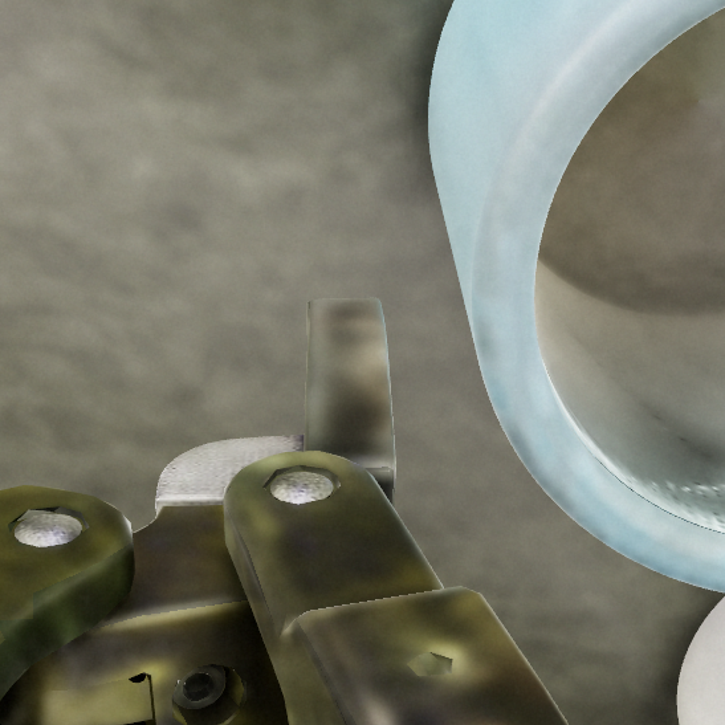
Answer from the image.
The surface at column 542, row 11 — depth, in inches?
7.5in
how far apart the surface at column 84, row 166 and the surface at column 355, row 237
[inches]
1.8in
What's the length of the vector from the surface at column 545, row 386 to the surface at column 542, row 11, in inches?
1.7in
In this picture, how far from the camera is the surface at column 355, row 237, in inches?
10.6in
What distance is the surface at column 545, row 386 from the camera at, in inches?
7.4in
